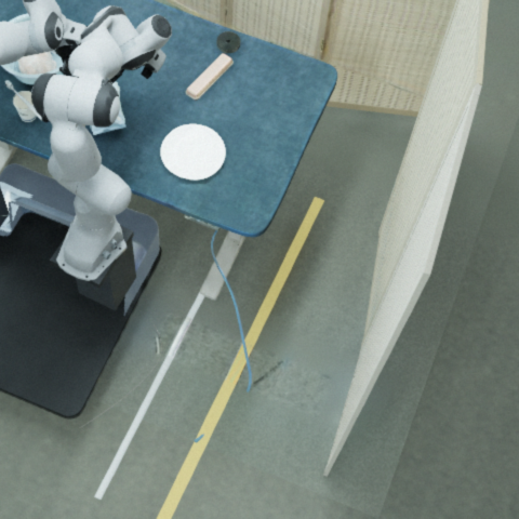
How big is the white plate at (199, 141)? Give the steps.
Actual size ≈ 21.0 cm
Edge pixels: (160, 151), (225, 151)
Size in the image = 225 − 160 = 65 px
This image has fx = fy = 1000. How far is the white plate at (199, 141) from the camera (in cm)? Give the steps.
Depth = focal length × actual size / size in the image = 1000 × 21.0 / 65 = 323.1 cm
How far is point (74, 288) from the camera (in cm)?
358.9
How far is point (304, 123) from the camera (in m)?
3.297
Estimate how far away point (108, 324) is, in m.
3.536
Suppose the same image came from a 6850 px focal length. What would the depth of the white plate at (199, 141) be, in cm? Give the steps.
Depth = focal length × actual size / size in the image = 6850 × 21.0 / 65 = 2213.1 cm
